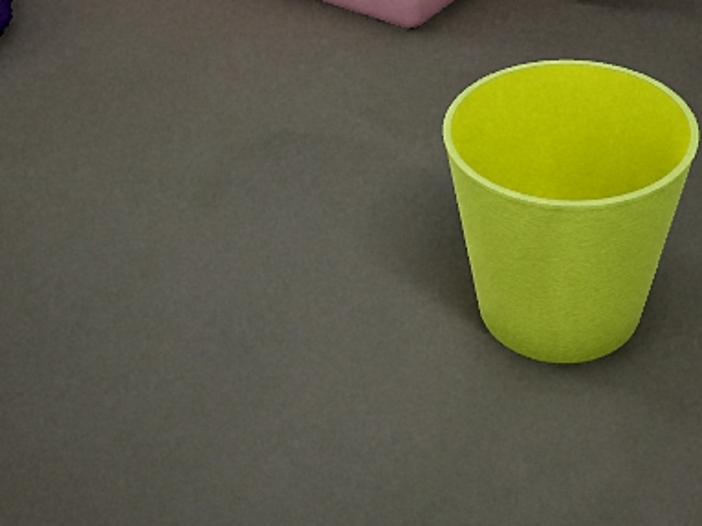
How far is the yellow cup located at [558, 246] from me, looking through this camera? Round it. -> 12 in
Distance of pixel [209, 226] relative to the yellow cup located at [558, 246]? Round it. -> 7 in
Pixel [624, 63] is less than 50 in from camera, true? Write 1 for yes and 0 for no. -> 1
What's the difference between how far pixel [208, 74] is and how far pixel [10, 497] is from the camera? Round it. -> 7 in
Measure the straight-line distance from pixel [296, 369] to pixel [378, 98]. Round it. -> 7 in
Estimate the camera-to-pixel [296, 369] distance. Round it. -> 14 in
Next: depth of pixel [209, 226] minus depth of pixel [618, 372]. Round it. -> 3 in
